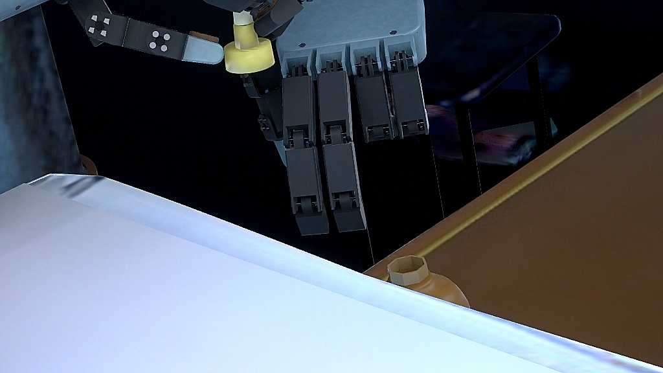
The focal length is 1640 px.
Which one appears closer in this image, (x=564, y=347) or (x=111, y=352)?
(x=564, y=347)

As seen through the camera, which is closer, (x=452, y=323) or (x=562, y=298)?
(x=452, y=323)

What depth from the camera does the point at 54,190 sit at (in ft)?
3.383

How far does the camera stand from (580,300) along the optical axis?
1.179m

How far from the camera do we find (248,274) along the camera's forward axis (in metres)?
0.872

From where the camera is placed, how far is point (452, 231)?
4.317 ft

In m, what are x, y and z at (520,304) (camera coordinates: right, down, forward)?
(0.137, 0.085, 1.189)

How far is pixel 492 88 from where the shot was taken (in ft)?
7.264

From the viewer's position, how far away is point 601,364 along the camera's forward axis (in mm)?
730

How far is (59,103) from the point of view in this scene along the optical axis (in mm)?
1269

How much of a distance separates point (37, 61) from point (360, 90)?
0.825 ft

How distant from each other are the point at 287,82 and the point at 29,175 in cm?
22.1

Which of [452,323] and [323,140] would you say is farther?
[323,140]

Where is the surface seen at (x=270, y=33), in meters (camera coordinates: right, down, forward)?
(-0.038, -0.095, 1.023)

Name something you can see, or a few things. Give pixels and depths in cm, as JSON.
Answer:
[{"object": "dark furniture", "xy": [480, 39], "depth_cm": 234.0}]

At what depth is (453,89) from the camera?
2185mm

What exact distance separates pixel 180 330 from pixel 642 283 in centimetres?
46.7

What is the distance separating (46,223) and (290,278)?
0.641ft
